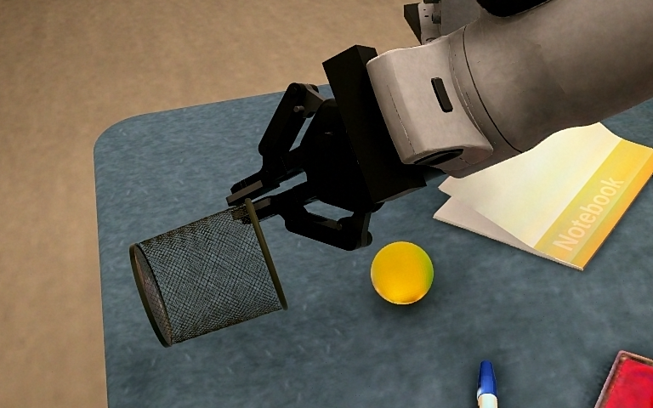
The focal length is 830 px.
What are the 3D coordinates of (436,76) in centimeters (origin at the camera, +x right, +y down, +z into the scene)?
(6.4, -7.4, 48.2)

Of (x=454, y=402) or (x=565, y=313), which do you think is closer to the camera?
(x=454, y=402)

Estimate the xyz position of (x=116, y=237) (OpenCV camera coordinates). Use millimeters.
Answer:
(-201, 32, 796)

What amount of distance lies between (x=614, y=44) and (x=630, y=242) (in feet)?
1.091

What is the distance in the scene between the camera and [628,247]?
0.730 meters

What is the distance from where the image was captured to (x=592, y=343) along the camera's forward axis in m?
0.641

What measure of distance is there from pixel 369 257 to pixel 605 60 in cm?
33.9

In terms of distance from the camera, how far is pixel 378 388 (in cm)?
62.1

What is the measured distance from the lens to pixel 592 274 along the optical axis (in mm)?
705

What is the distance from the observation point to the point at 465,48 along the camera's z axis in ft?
1.616

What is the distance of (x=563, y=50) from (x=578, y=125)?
0.054 m

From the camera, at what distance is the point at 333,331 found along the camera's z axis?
0.673 m

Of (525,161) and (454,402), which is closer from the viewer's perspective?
(454,402)

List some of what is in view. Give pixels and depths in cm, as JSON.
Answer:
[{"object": "black mesh pen cup", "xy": [159, 322], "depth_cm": 60.1}, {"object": "yellow ball", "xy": [412, 269], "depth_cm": 66.1}]

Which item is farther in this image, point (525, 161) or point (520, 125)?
point (525, 161)

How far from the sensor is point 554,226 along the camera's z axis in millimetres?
752

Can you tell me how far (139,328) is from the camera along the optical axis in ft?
2.270

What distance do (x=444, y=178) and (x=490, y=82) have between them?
35.9 centimetres
